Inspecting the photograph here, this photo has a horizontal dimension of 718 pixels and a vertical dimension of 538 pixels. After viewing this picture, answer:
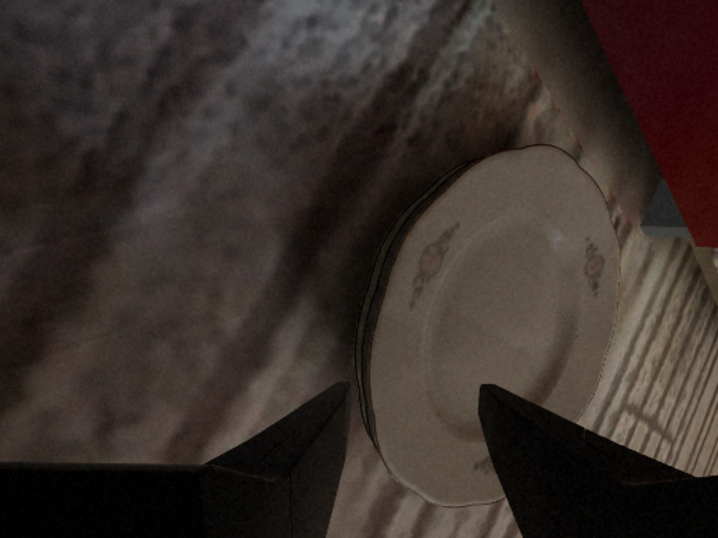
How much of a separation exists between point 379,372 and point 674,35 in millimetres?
182

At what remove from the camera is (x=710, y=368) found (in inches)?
17.15

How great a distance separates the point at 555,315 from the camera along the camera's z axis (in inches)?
7.65

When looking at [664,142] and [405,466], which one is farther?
[664,142]

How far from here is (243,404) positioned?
0.477 ft

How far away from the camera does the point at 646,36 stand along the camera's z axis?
13.8cm

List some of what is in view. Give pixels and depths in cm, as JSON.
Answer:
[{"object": "white floral plate", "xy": [471, 264], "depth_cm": 15.7}]

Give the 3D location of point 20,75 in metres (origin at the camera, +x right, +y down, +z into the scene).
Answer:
(-0.093, -0.053, 0.106)

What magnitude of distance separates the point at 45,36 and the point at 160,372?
107 millimetres

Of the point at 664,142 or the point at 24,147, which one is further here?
the point at 664,142

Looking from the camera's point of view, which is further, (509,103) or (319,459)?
(509,103)

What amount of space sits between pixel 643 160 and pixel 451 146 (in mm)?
215

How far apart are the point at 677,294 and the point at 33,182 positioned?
1.665 feet

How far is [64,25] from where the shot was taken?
0.108 m

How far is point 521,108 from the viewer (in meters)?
0.195

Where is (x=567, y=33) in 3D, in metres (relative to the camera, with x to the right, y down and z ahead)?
(0.131, -0.145, 0.204)

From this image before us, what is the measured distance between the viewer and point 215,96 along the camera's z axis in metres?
0.127

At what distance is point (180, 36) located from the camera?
12.0 centimetres
